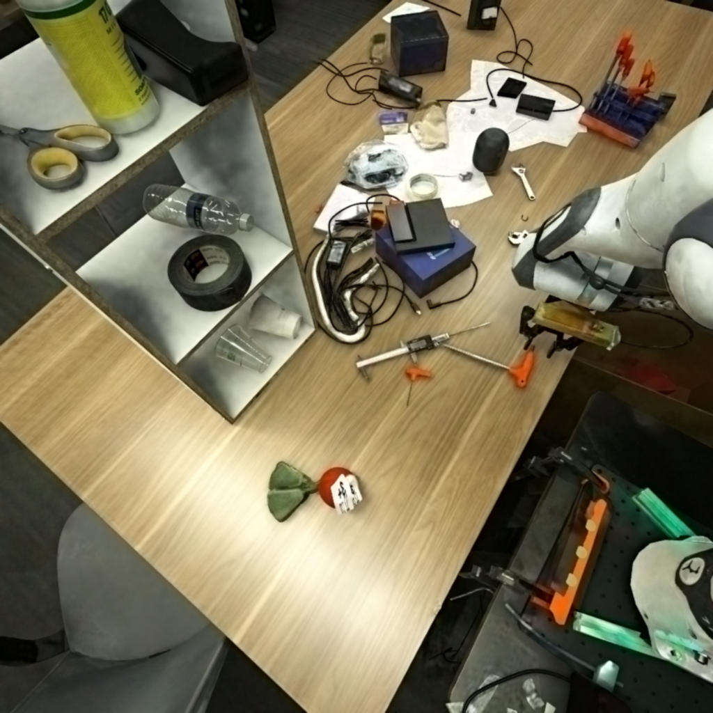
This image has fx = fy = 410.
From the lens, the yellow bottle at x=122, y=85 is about 0.401 metres away.
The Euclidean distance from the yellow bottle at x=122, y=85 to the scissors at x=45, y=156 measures 0.106 metres.
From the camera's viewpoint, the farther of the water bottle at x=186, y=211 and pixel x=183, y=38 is the water bottle at x=186, y=211.
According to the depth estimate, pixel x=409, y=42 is 1.363 metres from the camera.
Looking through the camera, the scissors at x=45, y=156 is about 0.415 metres away.
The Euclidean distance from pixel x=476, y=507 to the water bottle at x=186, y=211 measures 0.794 metres.
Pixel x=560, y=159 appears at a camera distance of 1.251 metres.
